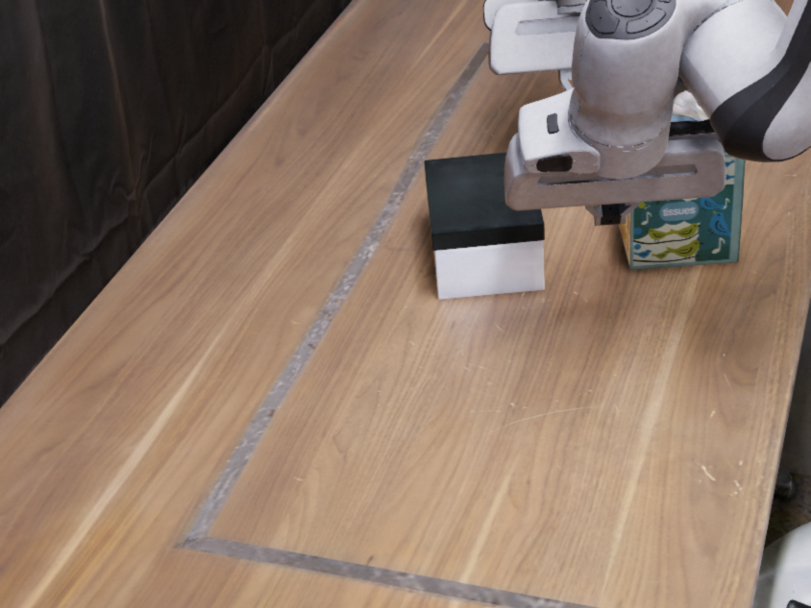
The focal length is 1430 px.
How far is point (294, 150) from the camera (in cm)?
180.8
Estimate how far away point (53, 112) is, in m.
1.475
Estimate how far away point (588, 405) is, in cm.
131.8
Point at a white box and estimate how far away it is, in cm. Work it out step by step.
Position in the image: (470, 278)
Opposite edges: (436, 275), (543, 265)
Apparent size = sqrt((543 - 436)^2 + (275 - 265)^2) = 107 px
True size: about 11.0 cm
Depth = focal length * true size / apparent size = 1430 * 11.0 / 107 = 147.0 cm
